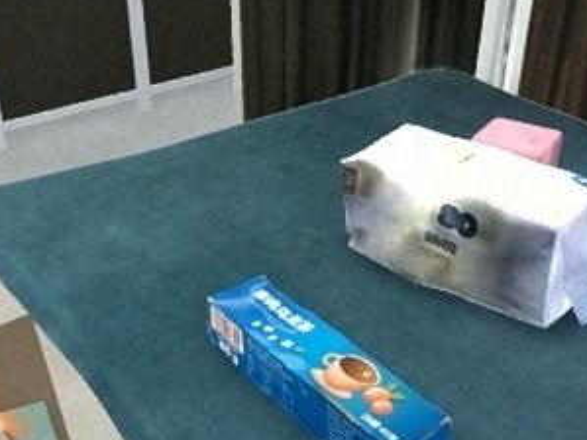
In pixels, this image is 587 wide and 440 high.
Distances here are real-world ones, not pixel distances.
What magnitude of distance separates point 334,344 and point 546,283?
0.608 ft

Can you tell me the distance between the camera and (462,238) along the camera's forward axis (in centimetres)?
69.9

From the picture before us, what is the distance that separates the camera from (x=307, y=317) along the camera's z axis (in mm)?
625

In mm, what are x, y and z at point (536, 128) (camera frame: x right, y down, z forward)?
(244, -89, 863)

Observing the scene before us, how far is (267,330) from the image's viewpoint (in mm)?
610

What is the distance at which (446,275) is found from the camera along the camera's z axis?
0.716 metres

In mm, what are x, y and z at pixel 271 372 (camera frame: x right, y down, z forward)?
(-15, 109, 598)

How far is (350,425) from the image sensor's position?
53.1 centimetres

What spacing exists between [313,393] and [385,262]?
22.0 cm

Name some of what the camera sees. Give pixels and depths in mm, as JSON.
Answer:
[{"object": "blue box", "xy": [389, 437], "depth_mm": 515}, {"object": "white package", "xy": [417, 203], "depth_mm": 713}]

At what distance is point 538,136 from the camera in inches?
33.26

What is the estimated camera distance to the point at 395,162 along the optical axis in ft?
2.382

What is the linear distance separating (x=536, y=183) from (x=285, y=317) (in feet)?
0.754

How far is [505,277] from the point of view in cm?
68.2
